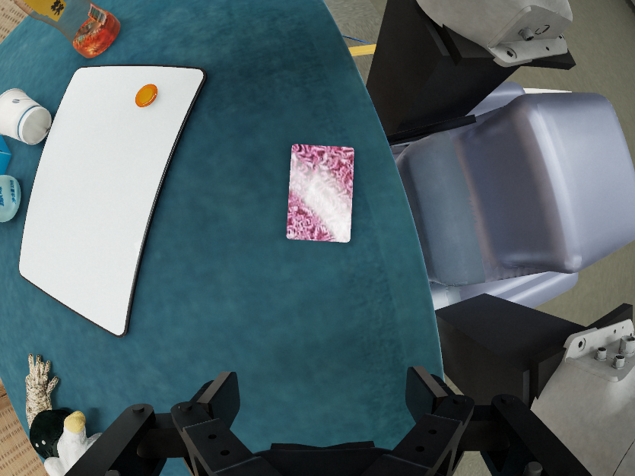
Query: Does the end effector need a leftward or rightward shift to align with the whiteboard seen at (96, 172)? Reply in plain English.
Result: Relative to the gripper, the whiteboard is on the left.
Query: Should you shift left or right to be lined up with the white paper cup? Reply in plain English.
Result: In the photo, the white paper cup is found to the left of the gripper.
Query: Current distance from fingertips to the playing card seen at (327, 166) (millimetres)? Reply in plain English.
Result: The playing card sits 186 mm from the gripper's fingertips.
